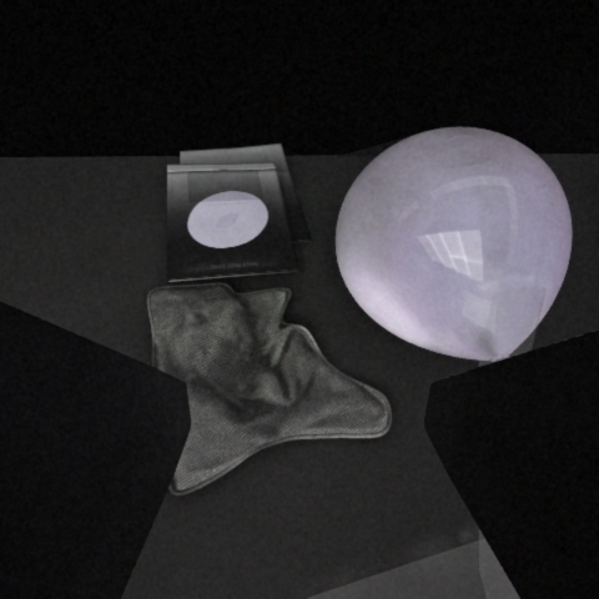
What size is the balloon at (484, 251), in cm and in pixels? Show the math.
True size ~ 15.4 cm
Endpoints: (352, 185), (559, 289)
Size in the image = sqrt((559 - 352)**2 + (289 - 185)**2) = 232 px
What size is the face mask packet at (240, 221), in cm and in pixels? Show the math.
True size ~ 12.5 cm
Endpoints: (167, 227), (286, 218)
Size in the image = sqrt((286 - 167)**2 + (227 - 218)**2) = 119 px
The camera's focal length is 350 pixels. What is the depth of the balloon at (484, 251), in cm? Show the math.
Distance from the camera = focal length * true size / size in the image = 350 * 15.4 / 232 = 23.2 cm
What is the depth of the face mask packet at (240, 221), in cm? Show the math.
Distance from the camera = focal length * true size / size in the image = 350 * 12.5 / 119 = 36.8 cm
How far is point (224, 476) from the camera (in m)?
0.26
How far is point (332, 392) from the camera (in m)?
0.29
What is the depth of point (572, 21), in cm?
68.8
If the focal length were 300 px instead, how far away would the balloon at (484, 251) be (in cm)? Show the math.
Distance from the camera = focal length * true size / size in the image = 300 * 15.4 / 232 = 19.9 cm
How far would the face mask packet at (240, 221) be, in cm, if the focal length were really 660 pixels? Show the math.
Distance from the camera = focal length * true size / size in the image = 660 * 12.5 / 119 = 69.3 cm
